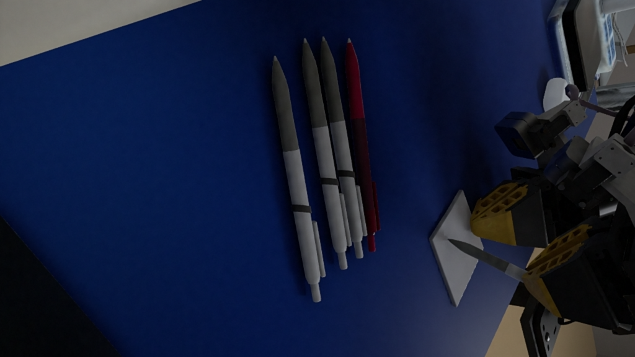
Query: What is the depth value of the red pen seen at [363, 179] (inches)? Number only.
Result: 12.5
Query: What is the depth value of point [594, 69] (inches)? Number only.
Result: 28.6
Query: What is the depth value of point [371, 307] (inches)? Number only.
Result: 13.2
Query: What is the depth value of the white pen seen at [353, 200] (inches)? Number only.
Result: 12.0
